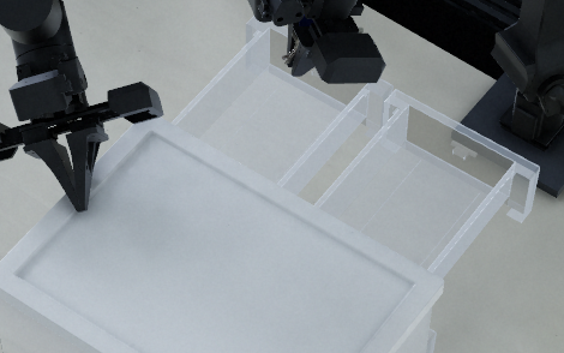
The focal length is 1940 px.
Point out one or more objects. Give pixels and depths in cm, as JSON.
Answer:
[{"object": "white plastic drawer cabinet", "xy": [162, 306], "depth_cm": 177.9}]

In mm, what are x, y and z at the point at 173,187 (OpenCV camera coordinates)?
(-104, 11, 1862)

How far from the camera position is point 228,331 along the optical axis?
5.786ft

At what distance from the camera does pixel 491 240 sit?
211.6 cm

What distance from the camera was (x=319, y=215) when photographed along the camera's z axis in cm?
184.1

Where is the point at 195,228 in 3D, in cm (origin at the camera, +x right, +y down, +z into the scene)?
(-8.2, 4.9, 183.3)

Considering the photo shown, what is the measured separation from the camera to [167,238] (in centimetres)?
182.6

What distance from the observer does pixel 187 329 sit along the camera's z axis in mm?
1764

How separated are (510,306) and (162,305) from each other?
45.4cm

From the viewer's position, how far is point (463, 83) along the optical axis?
2.25 metres

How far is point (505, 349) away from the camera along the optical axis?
2.03 metres

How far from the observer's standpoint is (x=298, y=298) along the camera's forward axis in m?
1.79
